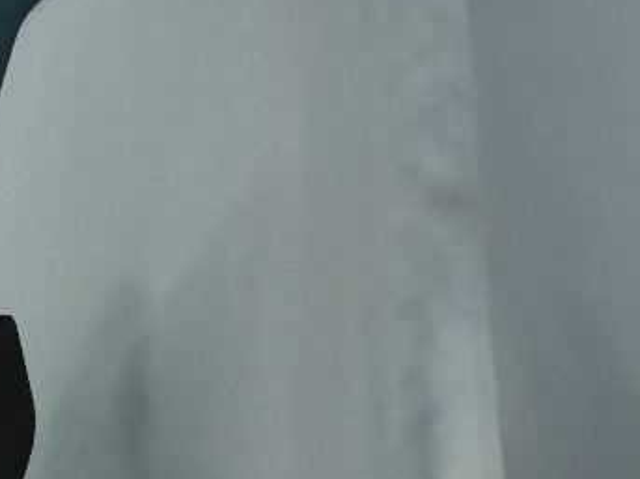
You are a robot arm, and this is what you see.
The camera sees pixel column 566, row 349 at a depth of 15.2 centimetres.
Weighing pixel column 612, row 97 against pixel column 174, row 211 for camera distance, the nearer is pixel column 174, row 211.
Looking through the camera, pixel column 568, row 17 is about 20.6 centimetres away.
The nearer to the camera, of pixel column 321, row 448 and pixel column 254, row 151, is pixel column 321, row 448.
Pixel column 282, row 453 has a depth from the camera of 12.8 centimetres.
